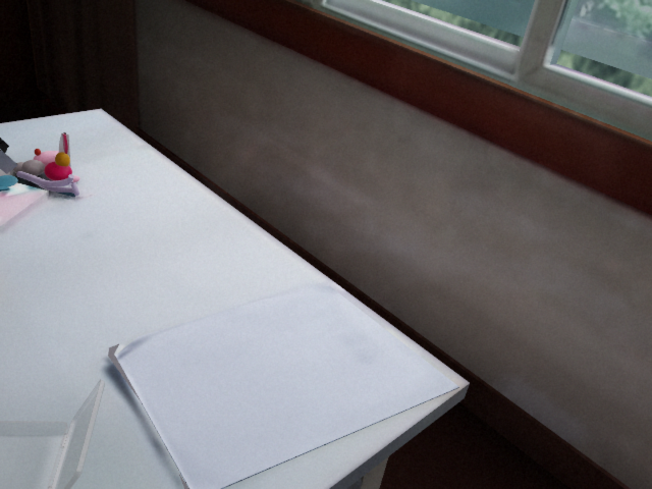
Q1. Work out how far the crimson toy near (60, 173) is from the camera's viewpoint. (Unit: centimeters) Spell it out.
A1. ninety-two centimetres

Q2. I need to know if the flat pastel rectangle near (21, 194) is closer than 68 centimetres to the camera. Reply YES or NO.
A2. NO

Q3. Looking at this photo, what's the depth of the small grey toy near (35, 170) (centimeters)? Spell it out.
A3. ninety-three centimetres

Q4. Depth check: which is nearer the camera, pixel (327, 411) or pixel (87, 104)?
A4. pixel (327, 411)

Q5. Which one is deeper in the image, pixel (281, 33) or pixel (413, 483)?
A5. pixel (281, 33)

